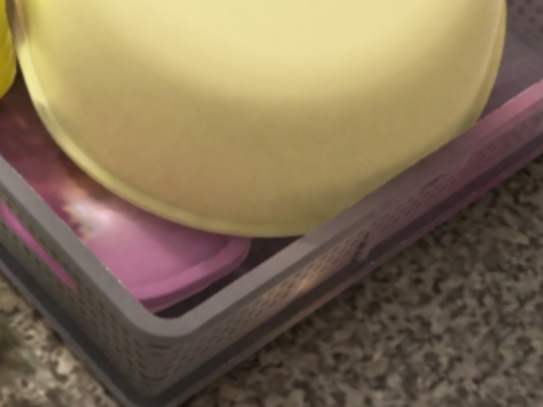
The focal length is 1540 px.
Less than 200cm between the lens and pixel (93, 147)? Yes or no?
Yes.
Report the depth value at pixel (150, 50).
79.4cm.
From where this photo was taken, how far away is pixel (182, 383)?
88.2cm.
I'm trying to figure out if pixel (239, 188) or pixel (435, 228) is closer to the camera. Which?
Pixel (239, 188).
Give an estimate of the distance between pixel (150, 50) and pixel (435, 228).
27.2cm.
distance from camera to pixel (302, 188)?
85.3cm.
